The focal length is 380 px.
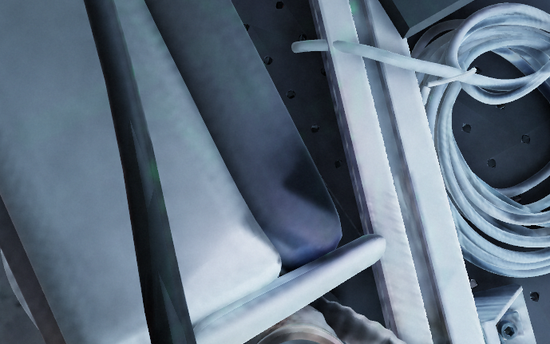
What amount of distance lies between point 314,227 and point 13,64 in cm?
13.2

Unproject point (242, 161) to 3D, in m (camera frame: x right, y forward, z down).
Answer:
(-0.013, 0.155, -0.004)

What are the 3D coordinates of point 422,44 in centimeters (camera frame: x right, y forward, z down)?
(8.8, 21.6, -7.6)

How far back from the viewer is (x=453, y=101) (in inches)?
7.53

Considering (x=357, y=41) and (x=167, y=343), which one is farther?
(x=357, y=41)

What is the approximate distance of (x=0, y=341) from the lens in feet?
3.547

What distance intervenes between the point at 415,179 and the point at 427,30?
0.099 m

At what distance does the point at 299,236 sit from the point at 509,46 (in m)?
0.161

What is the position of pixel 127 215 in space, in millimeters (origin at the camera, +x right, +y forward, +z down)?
(-53, 144, 15)

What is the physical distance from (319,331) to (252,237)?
0.052m

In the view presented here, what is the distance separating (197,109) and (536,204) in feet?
0.630

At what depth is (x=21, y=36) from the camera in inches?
5.98

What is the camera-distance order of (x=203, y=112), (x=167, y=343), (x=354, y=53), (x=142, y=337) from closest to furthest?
(x=167, y=343) < (x=142, y=337) < (x=203, y=112) < (x=354, y=53)

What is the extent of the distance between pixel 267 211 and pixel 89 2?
0.104 meters

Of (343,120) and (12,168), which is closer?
(12,168)

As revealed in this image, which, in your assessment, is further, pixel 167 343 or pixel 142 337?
pixel 142 337

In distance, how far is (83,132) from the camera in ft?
0.485

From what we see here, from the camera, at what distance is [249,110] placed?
0.518 ft

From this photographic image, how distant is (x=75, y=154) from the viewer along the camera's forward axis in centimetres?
14.6

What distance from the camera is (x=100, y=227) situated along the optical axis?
0.467 feet

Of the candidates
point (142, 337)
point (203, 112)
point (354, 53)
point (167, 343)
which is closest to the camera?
point (167, 343)

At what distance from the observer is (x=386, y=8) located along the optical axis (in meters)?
0.182

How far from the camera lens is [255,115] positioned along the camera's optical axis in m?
0.158
